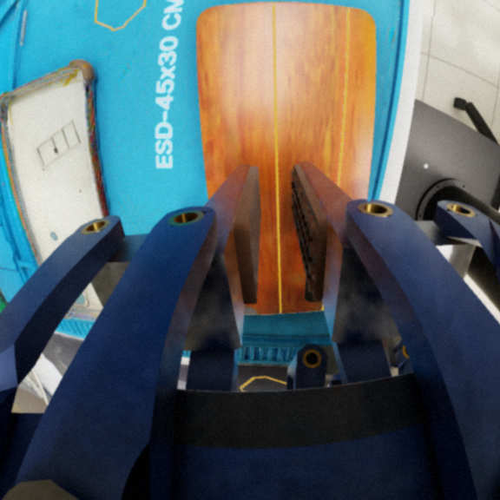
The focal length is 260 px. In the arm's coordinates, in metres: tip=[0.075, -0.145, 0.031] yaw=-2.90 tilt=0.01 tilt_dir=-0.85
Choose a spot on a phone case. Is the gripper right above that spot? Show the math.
Phone case: pixel (37, 198)
Where the gripper would land: (274, 178)
Offset right in the image ≈ -0.151 m
Offset up in the image ≈ 0.006 m, ignoring height (the point only appears below the landing spot because of the viewpoint)
Image right, in the arm's axes = (cos(yaw), sin(yaw)) = (cos(-2.90), sin(-2.90)) = (-0.971, -0.239)
Image up, in the arm's axes = (-sin(yaw), cos(yaw)) = (0.239, -0.971)
Move = offset right · image right + offset up · image up = -0.151 · (-0.971, -0.239) + 0.006 · (0.239, -0.971) = (0.148, 0.030) m
Goal = tip + move = (0.075, -0.145) + (0.148, 0.030) = (0.223, -0.115) m
Length of the move = √(0.148² + 0.030²) = 0.151 m
Lined up (within 0.02 m)? 0.151 ≥ 0.02, so no
